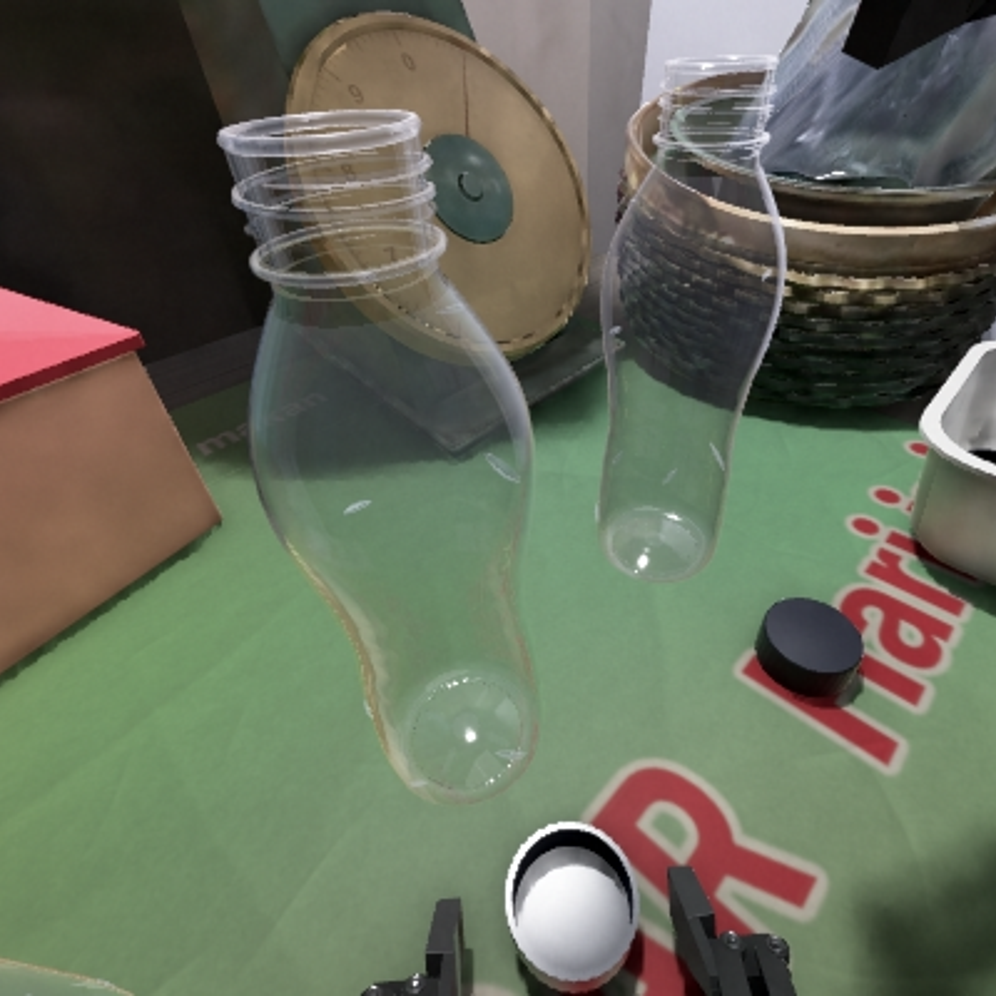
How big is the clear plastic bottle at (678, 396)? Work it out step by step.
Physical size ≈ 19.9 cm
Edge pixels: (655, 582), (721, 55)
Size in pixels = √((721 - 655)² + (582 - 55)²) = 531 px
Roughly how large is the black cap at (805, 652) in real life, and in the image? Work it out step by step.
Physical size ≈ 4.2 cm
Edge pixels: (787, 689), (829, 605)
Size in pixels = √((829 - 787)² + (689 - 605)²) = 94 px
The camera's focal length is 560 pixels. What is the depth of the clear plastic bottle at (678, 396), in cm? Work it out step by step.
Depth = focal length × physical size / size in pixels = 560 × 19.9 / 531 = 21.0 cm
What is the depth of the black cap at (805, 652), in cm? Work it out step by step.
Depth = focal length × physical size / size in pixels = 560 × 4.2 / 94 = 25.0 cm
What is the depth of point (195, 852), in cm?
20.0
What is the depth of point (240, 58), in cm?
35.7
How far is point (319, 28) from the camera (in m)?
0.34
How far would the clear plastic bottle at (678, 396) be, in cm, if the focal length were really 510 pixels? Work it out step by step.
Depth = focal length × physical size / size in pixels = 510 × 19.9 / 531 = 19.1 cm
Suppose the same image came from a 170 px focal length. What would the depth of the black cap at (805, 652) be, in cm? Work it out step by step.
Depth = focal length × physical size / size in pixels = 170 × 4.2 / 94 = 7.6 cm
